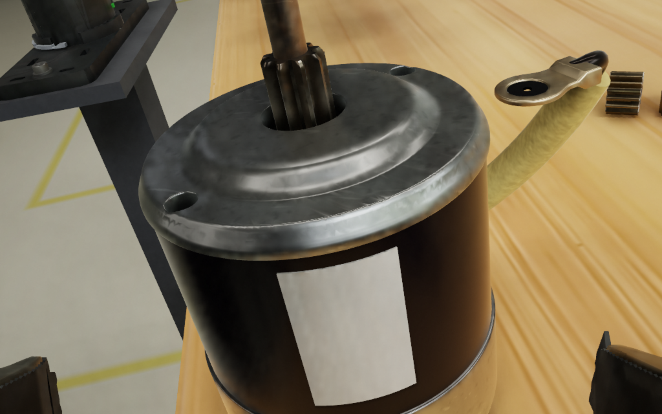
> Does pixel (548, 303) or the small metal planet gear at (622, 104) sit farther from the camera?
the small metal planet gear at (622, 104)
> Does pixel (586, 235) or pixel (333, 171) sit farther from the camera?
pixel (586, 235)
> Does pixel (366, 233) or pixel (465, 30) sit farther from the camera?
pixel (465, 30)
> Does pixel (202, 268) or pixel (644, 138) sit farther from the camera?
pixel (644, 138)
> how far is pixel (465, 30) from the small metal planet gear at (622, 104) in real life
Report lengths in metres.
~0.154 meters
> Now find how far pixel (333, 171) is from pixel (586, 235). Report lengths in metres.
~0.134 meters
